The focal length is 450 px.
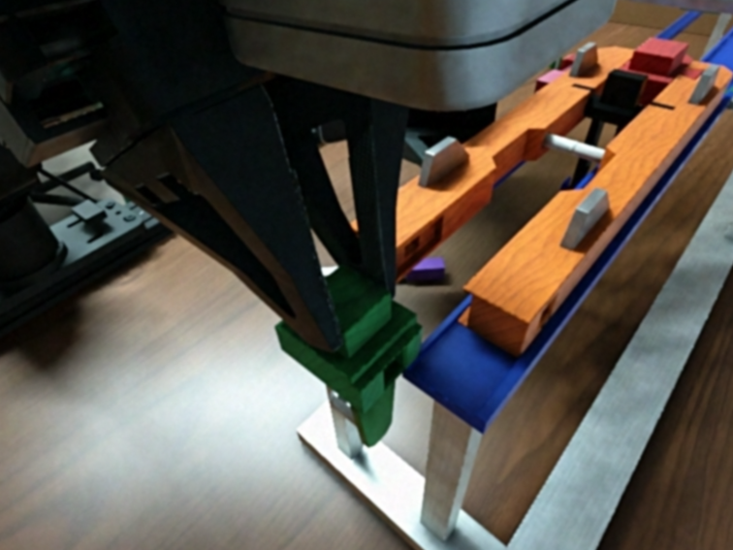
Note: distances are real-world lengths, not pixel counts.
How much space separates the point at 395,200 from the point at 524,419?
23.4 cm

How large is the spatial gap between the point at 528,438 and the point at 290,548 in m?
0.16

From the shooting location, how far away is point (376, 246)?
13.6cm

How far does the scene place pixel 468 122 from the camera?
0.31 metres

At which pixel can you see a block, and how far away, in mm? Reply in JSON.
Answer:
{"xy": [391, 329], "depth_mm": 150}

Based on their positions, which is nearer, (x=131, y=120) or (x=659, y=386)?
(x=131, y=120)

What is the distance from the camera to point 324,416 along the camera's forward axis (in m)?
0.30

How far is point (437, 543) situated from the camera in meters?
0.24

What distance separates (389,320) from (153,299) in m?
0.32

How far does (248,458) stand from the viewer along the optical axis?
0.29 meters

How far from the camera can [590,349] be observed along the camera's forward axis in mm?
344

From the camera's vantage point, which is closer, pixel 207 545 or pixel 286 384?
pixel 207 545

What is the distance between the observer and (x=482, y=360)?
0.16 metres

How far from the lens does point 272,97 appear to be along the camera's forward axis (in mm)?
134

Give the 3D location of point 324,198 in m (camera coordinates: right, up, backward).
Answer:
(-0.014, 0.026, -0.151)

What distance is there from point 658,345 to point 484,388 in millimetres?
242

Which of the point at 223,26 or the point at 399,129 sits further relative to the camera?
the point at 399,129

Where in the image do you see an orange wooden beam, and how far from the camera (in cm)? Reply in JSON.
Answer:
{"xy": [435, 195], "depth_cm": 20.4}

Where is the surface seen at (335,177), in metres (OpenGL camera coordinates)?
(-0.037, 0.116, -0.537)
